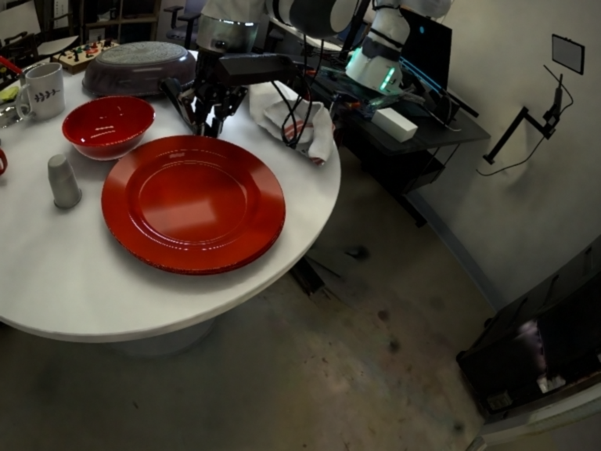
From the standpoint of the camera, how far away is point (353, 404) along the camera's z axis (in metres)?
0.952

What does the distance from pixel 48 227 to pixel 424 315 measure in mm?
1507

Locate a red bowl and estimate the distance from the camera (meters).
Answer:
(115, 135), 0.425 meters

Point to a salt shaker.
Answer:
(63, 180)

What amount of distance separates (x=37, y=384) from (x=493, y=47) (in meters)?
2.603

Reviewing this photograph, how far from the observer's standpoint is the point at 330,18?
1.030 ft

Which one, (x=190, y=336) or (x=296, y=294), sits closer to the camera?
(x=190, y=336)

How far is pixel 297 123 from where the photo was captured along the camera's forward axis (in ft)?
1.837

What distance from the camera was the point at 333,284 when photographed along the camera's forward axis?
4.262 feet

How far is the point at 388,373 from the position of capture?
1.078 meters

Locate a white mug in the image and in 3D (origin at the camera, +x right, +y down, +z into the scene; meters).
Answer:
[38,85], at (-0.490, -0.261, 0.340)

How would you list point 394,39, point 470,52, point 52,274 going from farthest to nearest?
point 470,52 > point 394,39 > point 52,274

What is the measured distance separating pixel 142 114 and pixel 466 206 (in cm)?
176.9

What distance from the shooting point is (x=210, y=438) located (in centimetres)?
73.0

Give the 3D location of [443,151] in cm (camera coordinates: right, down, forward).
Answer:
(91.5, -47.4, 166.7)

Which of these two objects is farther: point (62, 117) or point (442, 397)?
point (442, 397)

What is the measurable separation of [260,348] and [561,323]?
1125 mm

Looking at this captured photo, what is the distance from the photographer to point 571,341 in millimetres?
657

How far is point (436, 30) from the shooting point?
816 millimetres

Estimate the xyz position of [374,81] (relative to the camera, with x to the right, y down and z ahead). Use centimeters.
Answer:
(21.9, -42.6, 77.1)
